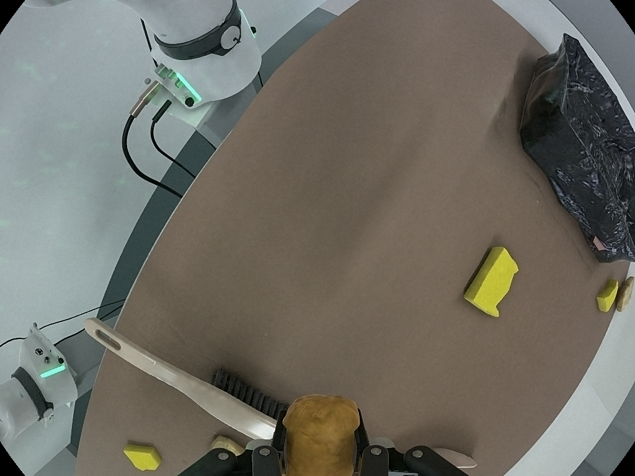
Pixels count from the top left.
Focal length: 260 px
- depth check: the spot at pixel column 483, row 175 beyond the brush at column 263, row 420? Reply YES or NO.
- YES
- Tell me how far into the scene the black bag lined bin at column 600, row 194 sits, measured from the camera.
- around 7.8 inches
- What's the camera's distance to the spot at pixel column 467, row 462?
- around 9.4 inches
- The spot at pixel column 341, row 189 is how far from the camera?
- around 10.6 inches
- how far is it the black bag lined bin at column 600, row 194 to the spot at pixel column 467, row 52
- around 11.0 inches
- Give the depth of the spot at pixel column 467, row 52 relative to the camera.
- around 10.6 inches
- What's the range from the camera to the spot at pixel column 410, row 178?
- around 10.6 inches
